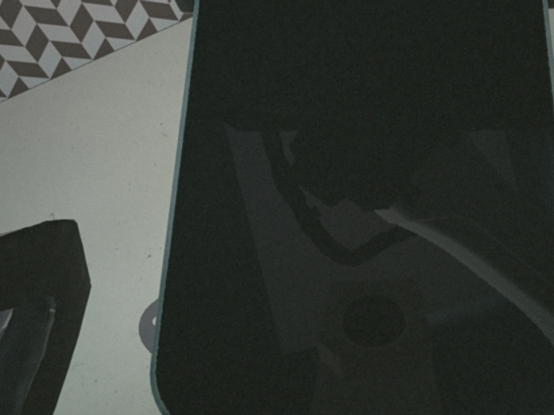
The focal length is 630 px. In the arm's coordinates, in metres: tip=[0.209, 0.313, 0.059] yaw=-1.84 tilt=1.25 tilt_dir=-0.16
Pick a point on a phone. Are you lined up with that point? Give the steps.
Phone: pixel (367, 188)
Going straight down, the gripper lands at: (360, 270)
Gap right in the image ≈ 0.005 m
Gap up in the image ≈ 0.010 m
Image right, in the arm's axes = (cos(yaw), sin(yaw)) = (cos(-1.84), sin(-1.84)) = (-0.266, -0.964)
Image up, in the arm's axes = (-sin(yaw), cos(yaw)) = (0.964, -0.266)
Move = gap right · image right + gap up · image up = 0.005 · (-0.266, -0.964) + 0.010 · (0.964, -0.266) = (0.008, -0.007) m
Goal = tip + move = (0.209, 0.313) + (0.008, -0.007) = (0.217, 0.306) m
Distance to move = √(0.008² + (-0.007)²) = 0.011 m
Lined up (within 0.02 m)? 0.011 < 0.02, so yes
